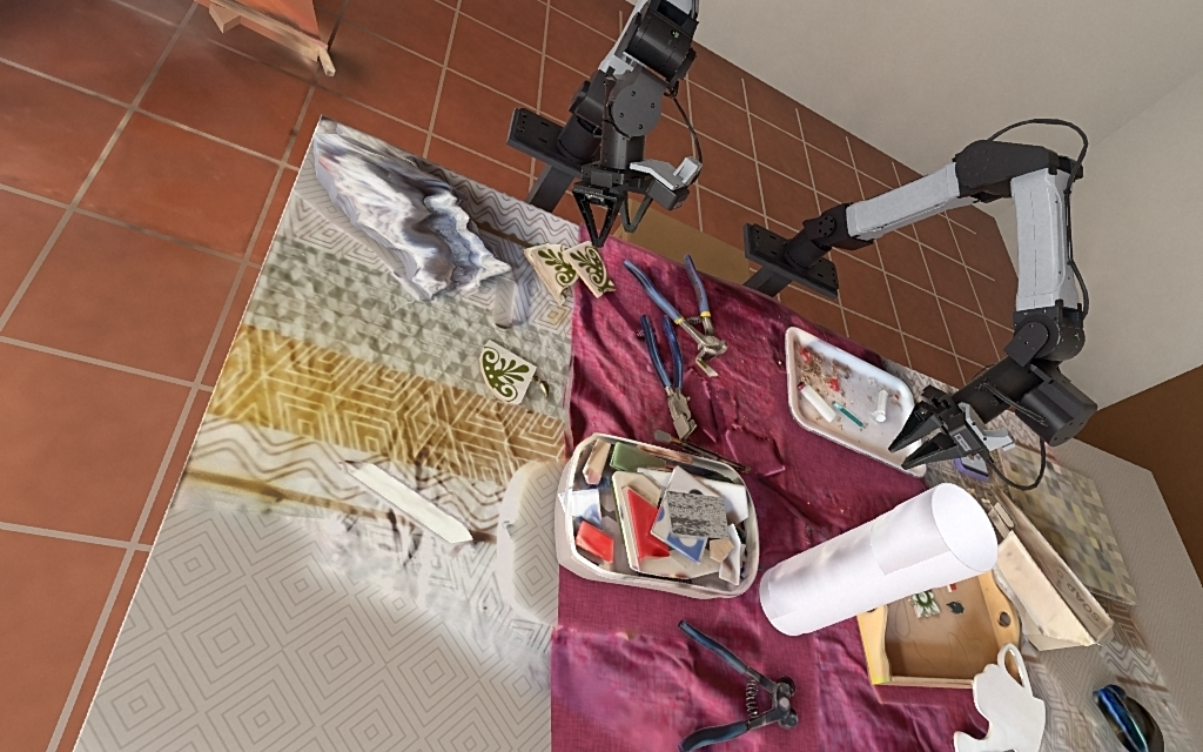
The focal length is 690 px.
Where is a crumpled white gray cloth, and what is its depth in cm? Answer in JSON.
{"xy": [423, 236], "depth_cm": 84.8}
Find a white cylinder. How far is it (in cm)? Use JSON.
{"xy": [960, 535], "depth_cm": 74.0}
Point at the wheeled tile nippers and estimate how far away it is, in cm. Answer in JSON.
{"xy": [785, 712], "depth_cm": 79.1}
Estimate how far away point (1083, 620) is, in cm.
104.3
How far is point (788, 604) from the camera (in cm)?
82.9
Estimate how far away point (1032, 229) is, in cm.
90.6
